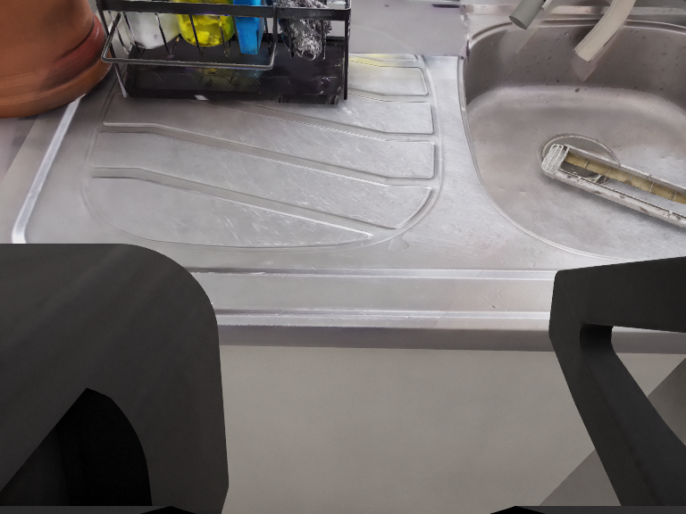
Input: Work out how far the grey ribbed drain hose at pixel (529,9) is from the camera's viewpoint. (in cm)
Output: 61.8 cm from the camera.
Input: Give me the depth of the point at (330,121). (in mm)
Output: Roughly 571 mm.
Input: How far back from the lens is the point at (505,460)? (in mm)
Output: I'd say 698 mm.
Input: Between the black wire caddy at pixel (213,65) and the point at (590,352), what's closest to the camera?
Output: The point at (590,352), by the look of it.
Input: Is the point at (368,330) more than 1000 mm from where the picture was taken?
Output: no
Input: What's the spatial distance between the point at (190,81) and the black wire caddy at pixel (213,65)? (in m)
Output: The distance is about 0.104 m.
